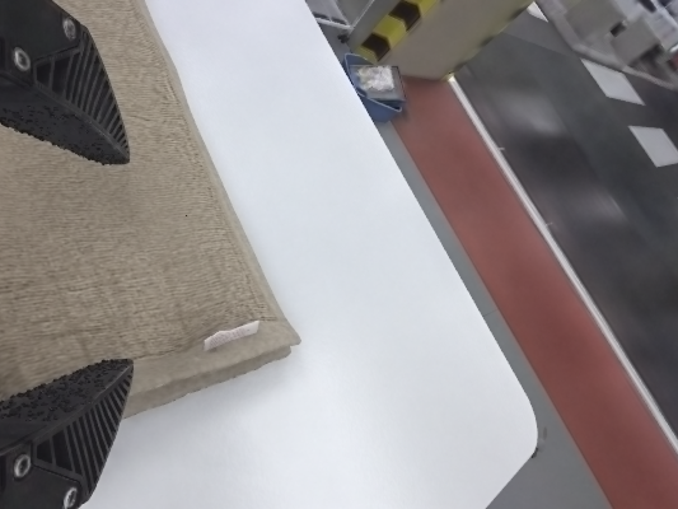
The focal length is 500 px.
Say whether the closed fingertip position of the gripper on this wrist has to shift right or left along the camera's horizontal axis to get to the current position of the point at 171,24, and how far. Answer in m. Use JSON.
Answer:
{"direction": "left", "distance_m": 0.049}

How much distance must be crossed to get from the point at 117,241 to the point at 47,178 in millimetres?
48

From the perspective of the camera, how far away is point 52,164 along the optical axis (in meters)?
0.259

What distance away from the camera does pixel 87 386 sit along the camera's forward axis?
15.4 cm

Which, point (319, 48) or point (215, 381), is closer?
point (215, 381)

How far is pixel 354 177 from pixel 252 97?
11.0 centimetres

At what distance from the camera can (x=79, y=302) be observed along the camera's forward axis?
0.232 m

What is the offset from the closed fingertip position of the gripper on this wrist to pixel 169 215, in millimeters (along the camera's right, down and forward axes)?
(-17, -26, 91)

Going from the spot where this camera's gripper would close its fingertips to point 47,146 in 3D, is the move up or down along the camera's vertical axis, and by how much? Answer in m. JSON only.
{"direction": "up", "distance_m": 0.061}

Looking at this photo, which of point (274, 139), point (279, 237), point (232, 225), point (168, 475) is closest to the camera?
point (168, 475)

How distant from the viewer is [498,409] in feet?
1.364

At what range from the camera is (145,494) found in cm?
22.3

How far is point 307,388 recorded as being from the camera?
12.04 inches

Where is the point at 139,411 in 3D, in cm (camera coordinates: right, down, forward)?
(-9.5, 7.5, 23.4)

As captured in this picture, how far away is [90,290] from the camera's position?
0.783ft

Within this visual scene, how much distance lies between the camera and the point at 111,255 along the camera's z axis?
254 mm

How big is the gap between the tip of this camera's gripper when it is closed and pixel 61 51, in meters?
0.088

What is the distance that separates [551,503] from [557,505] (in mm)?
35

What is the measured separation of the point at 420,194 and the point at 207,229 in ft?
6.222

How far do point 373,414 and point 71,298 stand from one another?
0.647ft

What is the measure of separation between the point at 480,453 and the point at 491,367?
8.4 cm

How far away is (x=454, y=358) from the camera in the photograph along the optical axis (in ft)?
1.350

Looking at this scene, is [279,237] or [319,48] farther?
[319,48]

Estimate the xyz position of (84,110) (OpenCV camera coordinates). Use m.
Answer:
(-0.072, -0.041, 0.139)

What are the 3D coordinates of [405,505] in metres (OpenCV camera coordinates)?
(0.040, 0.155, 0.311)

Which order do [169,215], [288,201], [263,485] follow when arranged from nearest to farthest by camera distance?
[263,485] < [169,215] < [288,201]

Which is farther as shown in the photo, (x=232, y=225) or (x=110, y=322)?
(x=232, y=225)
